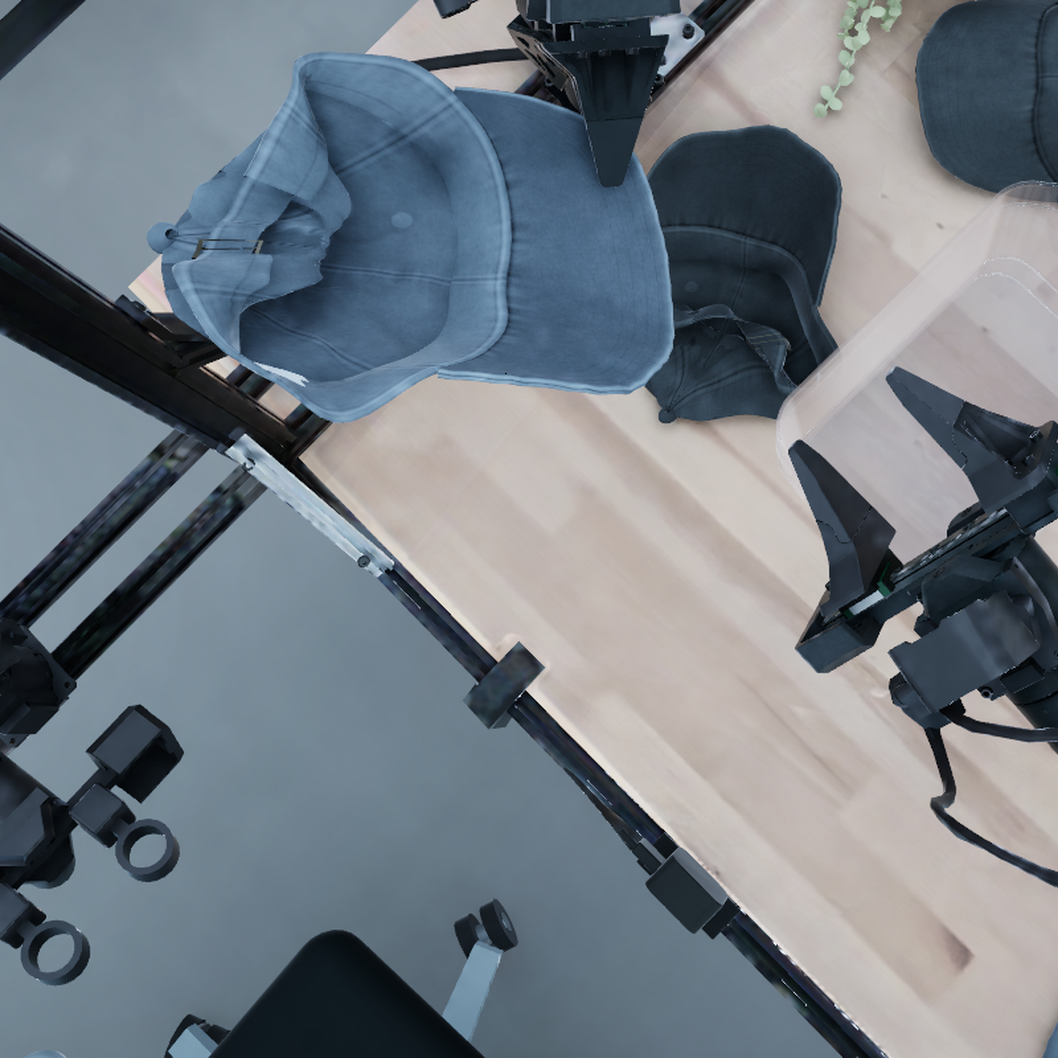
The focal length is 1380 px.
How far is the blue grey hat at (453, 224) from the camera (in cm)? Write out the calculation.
Real size: about 23.7 cm
Opposite edges: (162, 253), (655, 205)
Size in pixels = sqrt((655 - 162)^2 + (253 - 205)^2) = 495 px
Depth = focal length * real size / size in pixels = 1380 * 23.7 / 495 = 66.1 cm
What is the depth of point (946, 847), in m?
0.945
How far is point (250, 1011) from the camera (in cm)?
131.2
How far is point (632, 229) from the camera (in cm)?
69.1
